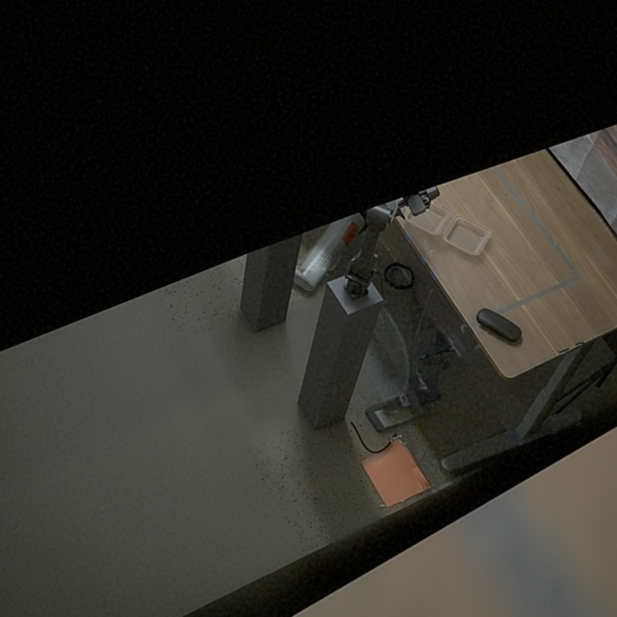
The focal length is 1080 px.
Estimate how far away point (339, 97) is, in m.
1.898
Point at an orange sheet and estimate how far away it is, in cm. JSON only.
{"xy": [389, 477], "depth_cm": 423.2}
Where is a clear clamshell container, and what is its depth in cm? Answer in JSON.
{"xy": [444, 222], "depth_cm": 382.2}
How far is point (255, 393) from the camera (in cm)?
431.9
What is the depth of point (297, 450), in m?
4.220
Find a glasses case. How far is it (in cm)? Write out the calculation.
Position in the image: (508, 332)
Opposite edges: (478, 312), (519, 337)
Size in pixels = sqrt((519 - 478)^2 + (337 - 312)^2) = 48 px
Physical size ≈ 16.3 cm
Distance = focal length * physical size / size in pixels = 1080 * 16.3 / 48 = 366.8 cm
